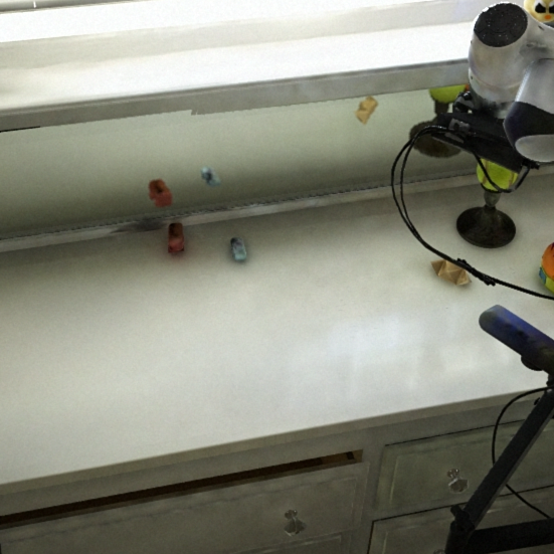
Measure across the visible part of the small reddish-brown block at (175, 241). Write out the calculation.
Physical size ~ 4.4 cm
Edges: (175, 223), (175, 252)
Apparent size = 252 - 223 = 29 px
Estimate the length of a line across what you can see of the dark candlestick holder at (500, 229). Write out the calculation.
Physical size ~ 8.5 cm
Edges: (471, 208), (514, 237)
Apparent size = sqrt((514 - 471)**2 + (237 - 208)**2) = 52 px
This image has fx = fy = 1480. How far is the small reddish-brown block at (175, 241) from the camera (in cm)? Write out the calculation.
Distance = focal length * physical size / apparent size = 1480 * 4.4 / 29 = 224.6 cm
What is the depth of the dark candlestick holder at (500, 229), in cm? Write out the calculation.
Distance = focal length * physical size / apparent size = 1480 * 8.5 / 52 = 241.9 cm
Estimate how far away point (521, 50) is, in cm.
191.1
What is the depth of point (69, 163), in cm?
216.2
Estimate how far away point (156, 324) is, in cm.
214.5
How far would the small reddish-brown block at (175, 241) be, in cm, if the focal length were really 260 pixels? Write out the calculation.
Distance = focal length * physical size / apparent size = 260 * 4.4 / 29 = 39.4 cm
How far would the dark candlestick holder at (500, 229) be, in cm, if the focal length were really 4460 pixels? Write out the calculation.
Distance = focal length * physical size / apparent size = 4460 * 8.5 / 52 = 729.0 cm
